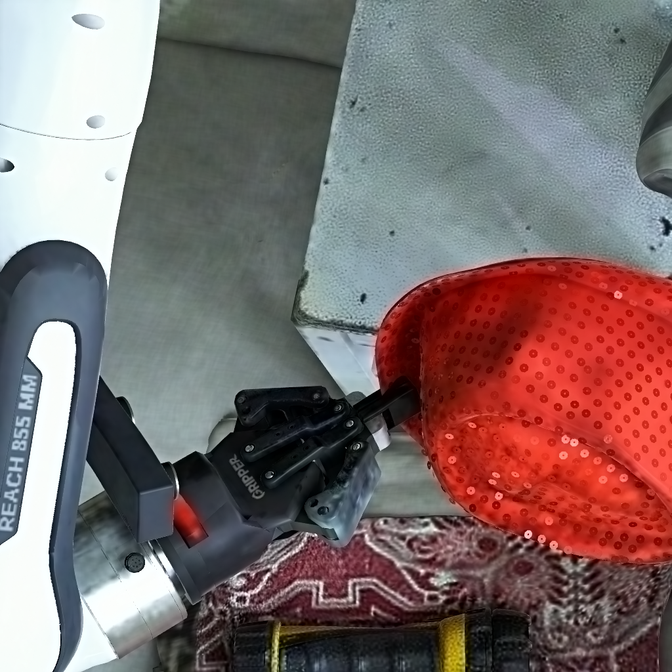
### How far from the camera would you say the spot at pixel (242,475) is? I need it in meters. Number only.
1.43

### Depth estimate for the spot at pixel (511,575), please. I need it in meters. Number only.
1.72

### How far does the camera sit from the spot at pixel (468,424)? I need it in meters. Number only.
1.37

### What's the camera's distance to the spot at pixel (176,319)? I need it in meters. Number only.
1.87

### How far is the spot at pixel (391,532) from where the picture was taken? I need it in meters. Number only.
1.73

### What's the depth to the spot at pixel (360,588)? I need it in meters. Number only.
1.72

